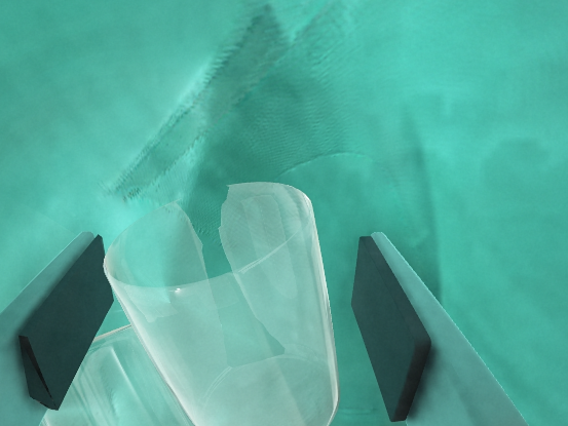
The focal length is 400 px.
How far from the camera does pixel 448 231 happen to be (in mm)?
111

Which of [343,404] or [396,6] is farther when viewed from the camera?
[343,404]

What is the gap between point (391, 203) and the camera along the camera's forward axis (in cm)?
11.7

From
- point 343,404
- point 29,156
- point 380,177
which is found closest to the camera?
point 29,156

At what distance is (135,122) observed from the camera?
0.10 metres

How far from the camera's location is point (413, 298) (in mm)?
73

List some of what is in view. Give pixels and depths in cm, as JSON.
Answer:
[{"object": "glass", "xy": [218, 369], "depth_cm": 8.3}]

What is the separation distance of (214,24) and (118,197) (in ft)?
0.21

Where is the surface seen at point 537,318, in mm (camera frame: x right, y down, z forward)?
(74, 31, 97)

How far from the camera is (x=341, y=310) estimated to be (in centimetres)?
14.2

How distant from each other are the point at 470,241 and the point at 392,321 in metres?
0.05

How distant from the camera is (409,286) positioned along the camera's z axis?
0.08 metres

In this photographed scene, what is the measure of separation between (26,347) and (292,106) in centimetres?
8.3

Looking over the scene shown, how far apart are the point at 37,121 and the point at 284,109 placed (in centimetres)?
6.4

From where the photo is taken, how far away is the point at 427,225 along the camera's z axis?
0.374ft

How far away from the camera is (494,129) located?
79mm

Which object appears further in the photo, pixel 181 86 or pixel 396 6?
pixel 181 86

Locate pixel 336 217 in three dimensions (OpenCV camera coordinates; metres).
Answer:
(0.017, 0.001, 0.128)
